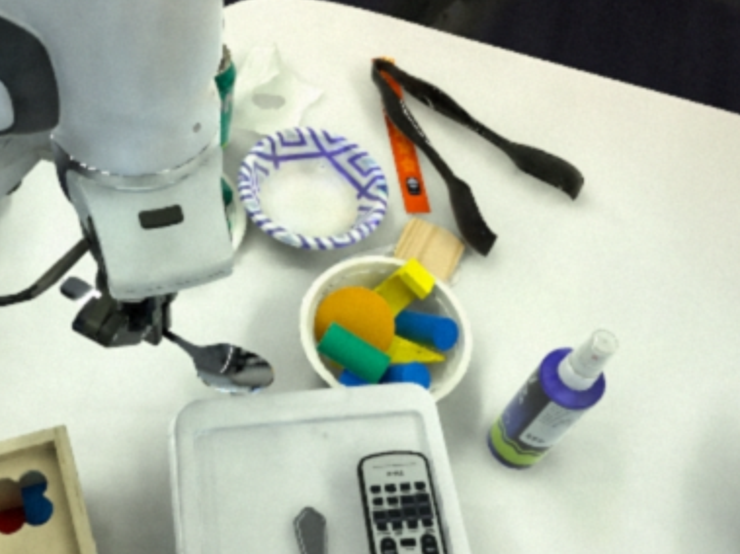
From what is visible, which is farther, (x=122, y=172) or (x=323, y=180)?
(x=323, y=180)

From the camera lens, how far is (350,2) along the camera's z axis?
2.217m

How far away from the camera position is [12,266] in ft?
2.633

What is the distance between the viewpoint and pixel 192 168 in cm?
43.7

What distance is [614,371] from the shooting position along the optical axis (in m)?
0.871

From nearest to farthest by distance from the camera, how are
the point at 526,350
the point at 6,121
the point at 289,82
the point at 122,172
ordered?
the point at 6,121 < the point at 122,172 < the point at 526,350 < the point at 289,82

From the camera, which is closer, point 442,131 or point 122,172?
point 122,172

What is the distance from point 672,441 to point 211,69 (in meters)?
0.616

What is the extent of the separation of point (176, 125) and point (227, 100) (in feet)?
1.486

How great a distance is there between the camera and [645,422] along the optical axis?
84.8 centimetres

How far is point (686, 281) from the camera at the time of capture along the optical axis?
0.949m

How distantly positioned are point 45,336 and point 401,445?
343 millimetres

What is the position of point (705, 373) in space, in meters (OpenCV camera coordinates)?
(0.324, 0.094, 0.891)

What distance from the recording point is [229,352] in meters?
0.629

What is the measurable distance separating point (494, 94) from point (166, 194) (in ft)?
2.235

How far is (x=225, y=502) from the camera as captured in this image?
605mm

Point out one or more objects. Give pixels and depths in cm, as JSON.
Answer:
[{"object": "yellow block", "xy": [414, 281], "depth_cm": 78.4}, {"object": "spray bottle", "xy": [569, 400], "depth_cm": 68.2}, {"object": "orange strip", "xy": [411, 188], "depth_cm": 94.0}, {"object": "silver spoon", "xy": [225, 367], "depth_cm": 62.5}, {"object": "crumpled paper tissue", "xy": [268, 73], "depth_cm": 93.5}]

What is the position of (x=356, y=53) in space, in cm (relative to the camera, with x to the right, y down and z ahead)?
(-1.7, -26.1, 104.0)
